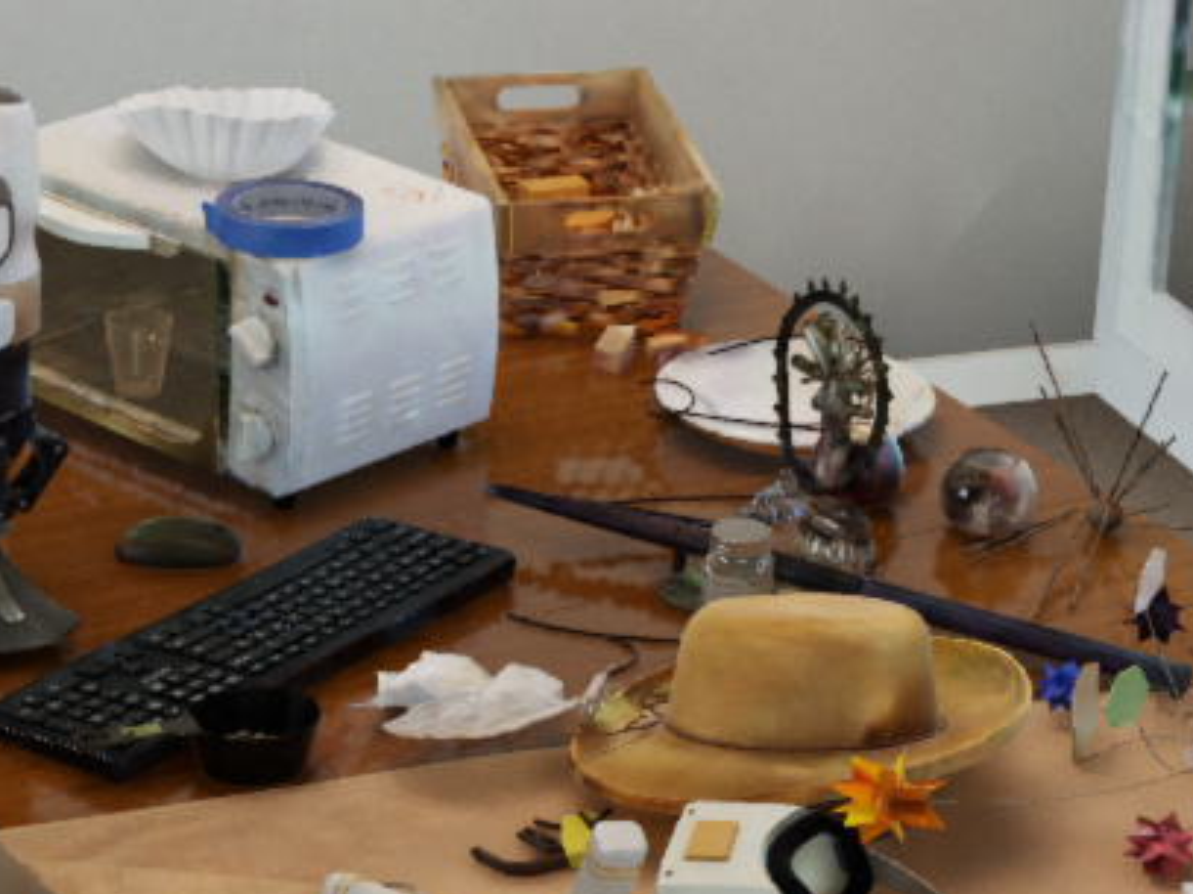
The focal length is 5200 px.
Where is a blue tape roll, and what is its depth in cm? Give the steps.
Pixel: (238, 215)
Edges: (205, 218), (363, 218)
Size in the image = 363 - 205 = 158 px
True size: about 11.8 cm
Distance = focal length * true size / size in the image = 5200 * 11.8 / 158 = 388.4 cm
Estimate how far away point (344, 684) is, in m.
3.645
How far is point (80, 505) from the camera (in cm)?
390.7
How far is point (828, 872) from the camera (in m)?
3.338
